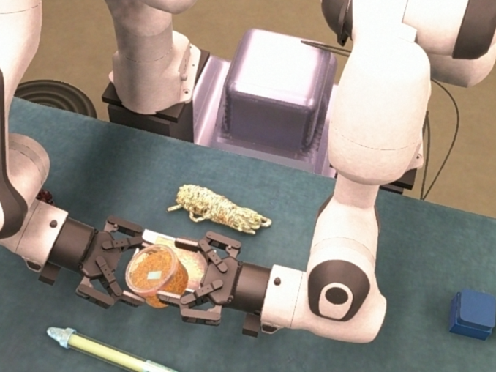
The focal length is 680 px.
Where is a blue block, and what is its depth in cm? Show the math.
Location: (464, 304)
Endpoints: (450, 308), (495, 319)
Span in the image = √((495 - 450)² + (319 - 308)²) = 46 px
Actual span ≈ 8.1 cm
Depth = focal length · actual span / span in the image = 680 · 8.1 / 46 = 119.7 cm
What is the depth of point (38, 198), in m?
1.287
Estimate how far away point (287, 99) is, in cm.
145.4
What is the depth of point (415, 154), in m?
1.342
